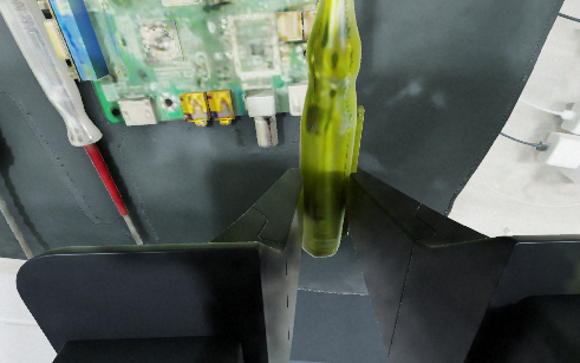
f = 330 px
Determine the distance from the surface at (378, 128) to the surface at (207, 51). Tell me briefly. Around 0.088 m.
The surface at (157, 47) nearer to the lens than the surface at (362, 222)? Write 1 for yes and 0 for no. 0
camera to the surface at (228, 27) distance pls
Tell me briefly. Roughly 0.140 m from the viewpoint.
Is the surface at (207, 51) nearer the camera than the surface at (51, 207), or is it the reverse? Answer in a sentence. The surface at (207, 51) sits closer.
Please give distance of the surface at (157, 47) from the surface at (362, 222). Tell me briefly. About 0.115 m.
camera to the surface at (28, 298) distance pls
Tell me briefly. Depth: 0.040 m.
